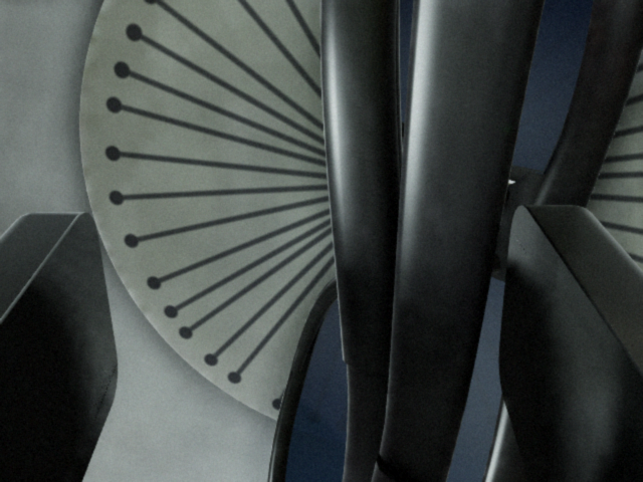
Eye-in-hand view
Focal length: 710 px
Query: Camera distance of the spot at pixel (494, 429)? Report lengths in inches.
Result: The depth is 4.4 in.
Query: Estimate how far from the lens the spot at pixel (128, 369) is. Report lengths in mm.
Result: Estimated at 143 mm.
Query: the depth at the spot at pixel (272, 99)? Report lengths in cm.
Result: Estimated at 10.7 cm.
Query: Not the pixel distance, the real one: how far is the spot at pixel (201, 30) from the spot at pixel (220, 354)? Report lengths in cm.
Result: roughly 5.7 cm
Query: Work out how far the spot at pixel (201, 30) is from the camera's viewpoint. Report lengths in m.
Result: Depth: 0.105 m.
